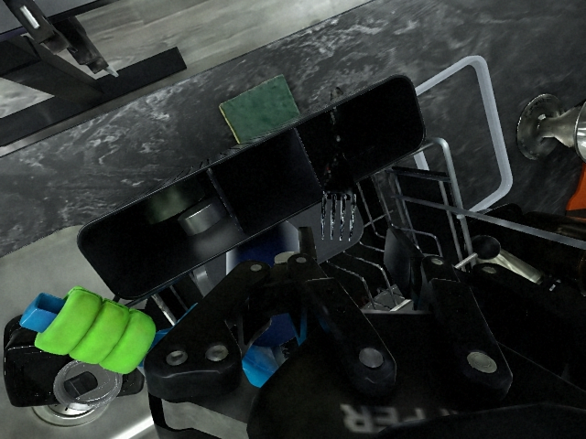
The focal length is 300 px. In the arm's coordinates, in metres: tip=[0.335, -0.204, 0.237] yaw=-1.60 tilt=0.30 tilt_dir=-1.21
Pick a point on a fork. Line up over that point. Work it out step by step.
Fork: at (339, 179)
Spot straight below the gripper: (269, 189)
Error right in the picture ~ 0.021 m
Error up in the picture ~ 0.029 m
Picture right, in the arm's axes = (cos(yaw), sin(yaw)) = (cos(-1.60), sin(-1.60)) = (-0.029, -1.000)
Picture up, in the arm's axes = (-sin(yaw), cos(yaw)) = (1.000, -0.029)
Move = error right * picture right + error up * picture up = 0.021 * (-0.029, -1.000) + 0.029 * (1.000, -0.029) = (0.028, -0.022) m
Goal = tip + move = (0.335, -0.204) + (0.028, -0.022) = (0.363, -0.226) m
Distance to move = sqrt(0.028**2 + (-0.022)**2) = 0.036 m
Already lined up (within 0.02 m)? 0.036 >= 0.02, so no
